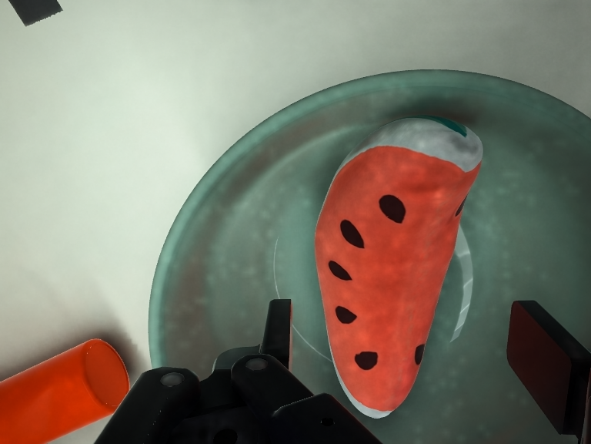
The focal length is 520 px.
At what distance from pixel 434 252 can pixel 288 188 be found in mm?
65

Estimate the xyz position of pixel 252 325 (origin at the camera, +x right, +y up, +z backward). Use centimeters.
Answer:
(-1.8, -4.4, -22.1)

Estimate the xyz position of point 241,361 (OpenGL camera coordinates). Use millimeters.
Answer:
(-12, -32, -119)

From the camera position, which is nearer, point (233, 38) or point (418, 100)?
point (418, 100)

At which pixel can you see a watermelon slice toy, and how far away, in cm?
[366, 299], 19.4 cm

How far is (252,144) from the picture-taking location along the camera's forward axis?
14.6cm

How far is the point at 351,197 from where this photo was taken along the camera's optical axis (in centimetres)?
17.3

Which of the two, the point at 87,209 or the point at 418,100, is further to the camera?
the point at 87,209

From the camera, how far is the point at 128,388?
256 millimetres

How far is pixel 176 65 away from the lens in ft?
0.739

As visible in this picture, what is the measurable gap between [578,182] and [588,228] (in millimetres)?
20

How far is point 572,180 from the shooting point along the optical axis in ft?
0.550

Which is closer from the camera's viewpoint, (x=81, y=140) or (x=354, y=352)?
(x=354, y=352)

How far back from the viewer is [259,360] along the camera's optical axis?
0.118m

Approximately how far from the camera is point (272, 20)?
8.66 inches

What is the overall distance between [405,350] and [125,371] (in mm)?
143

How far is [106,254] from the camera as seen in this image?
24.9cm

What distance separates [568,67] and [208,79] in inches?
6.15
